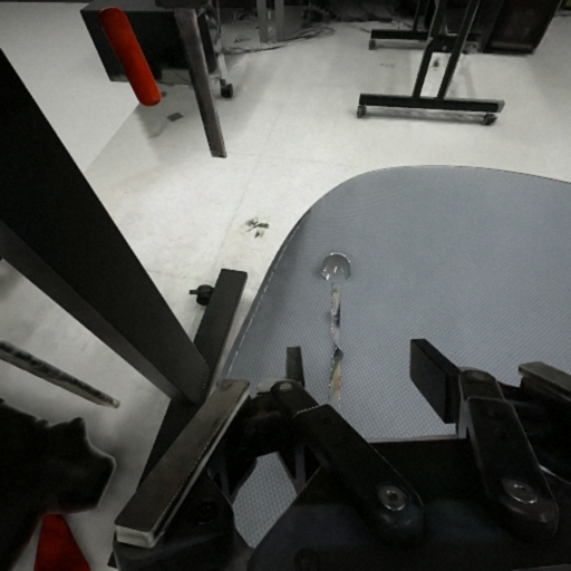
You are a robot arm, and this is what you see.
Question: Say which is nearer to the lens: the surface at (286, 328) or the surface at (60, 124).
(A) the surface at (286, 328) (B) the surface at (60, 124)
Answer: (A) the surface at (286, 328)

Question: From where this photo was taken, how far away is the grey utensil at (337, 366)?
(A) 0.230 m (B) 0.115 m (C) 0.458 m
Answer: (A) 0.230 m

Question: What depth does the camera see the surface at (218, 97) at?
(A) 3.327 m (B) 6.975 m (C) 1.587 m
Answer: (C) 1.587 m

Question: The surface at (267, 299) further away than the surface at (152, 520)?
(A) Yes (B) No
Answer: (A) Yes

